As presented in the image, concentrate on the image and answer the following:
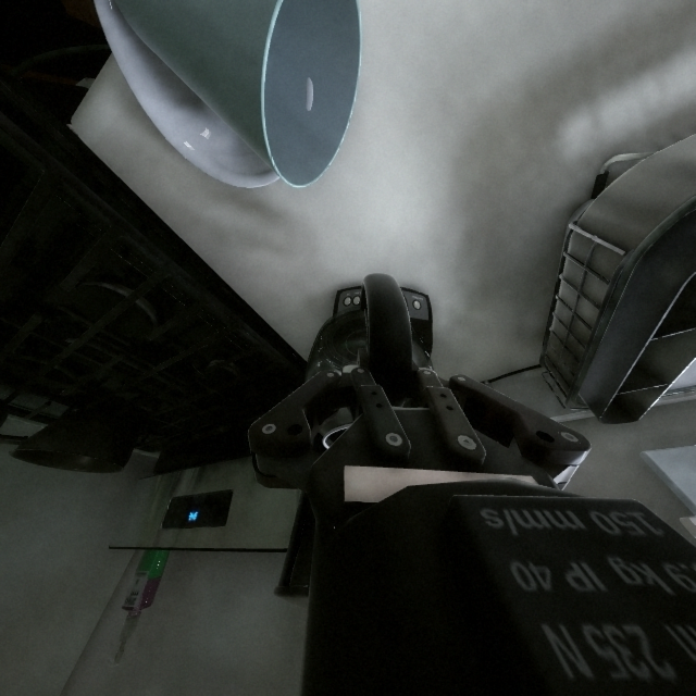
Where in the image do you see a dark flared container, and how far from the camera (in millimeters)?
[92,437], 470 millimeters

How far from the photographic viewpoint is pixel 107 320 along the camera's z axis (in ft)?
0.998

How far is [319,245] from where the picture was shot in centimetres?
25.9

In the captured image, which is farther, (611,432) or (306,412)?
(611,432)

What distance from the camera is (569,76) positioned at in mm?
166

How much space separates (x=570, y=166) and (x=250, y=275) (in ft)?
1.245

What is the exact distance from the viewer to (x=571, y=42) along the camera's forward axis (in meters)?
0.155

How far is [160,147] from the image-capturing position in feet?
0.646

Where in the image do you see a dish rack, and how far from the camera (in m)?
(591, 286), 0.202 m

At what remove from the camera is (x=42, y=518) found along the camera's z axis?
556mm

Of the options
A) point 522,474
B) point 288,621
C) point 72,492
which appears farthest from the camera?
point 72,492

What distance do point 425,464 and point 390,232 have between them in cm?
25.5

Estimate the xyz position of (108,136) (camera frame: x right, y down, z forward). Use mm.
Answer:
(-226, -199, 192)

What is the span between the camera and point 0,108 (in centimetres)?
18.1

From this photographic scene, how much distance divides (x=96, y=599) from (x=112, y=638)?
0.134 metres

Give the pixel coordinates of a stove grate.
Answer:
(91, 204)

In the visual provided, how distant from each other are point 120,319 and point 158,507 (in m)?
0.553

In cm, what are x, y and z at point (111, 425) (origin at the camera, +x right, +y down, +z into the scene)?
(-58.7, 19.3, 50.5)

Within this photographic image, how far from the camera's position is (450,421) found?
81mm

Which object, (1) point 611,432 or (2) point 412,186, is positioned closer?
(2) point 412,186

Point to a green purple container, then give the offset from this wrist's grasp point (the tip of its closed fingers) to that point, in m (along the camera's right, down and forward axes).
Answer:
[139,599], offset (-0.500, 0.561, 0.291)
